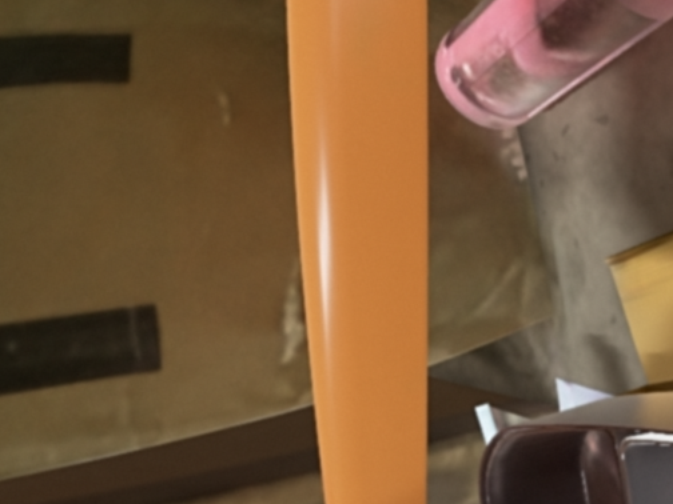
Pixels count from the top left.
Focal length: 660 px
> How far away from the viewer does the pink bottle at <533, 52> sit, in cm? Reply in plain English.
Measured from the camera, the pink bottle at <533, 52> is 34.3cm away.
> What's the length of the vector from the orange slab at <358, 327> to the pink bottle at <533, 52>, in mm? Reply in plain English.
The straight-line distance between the orange slab at <358, 327> and the pink bottle at <533, 52> is 292mm.
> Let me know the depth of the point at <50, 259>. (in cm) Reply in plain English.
The camera sees the point at <50, 259> at a depth of 32.4cm.
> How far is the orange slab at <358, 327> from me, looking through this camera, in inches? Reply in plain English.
The orange slab at <358, 327> is at a depth of 3.9in.
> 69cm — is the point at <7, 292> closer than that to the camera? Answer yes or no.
Yes.
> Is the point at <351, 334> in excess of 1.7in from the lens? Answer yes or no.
Yes.
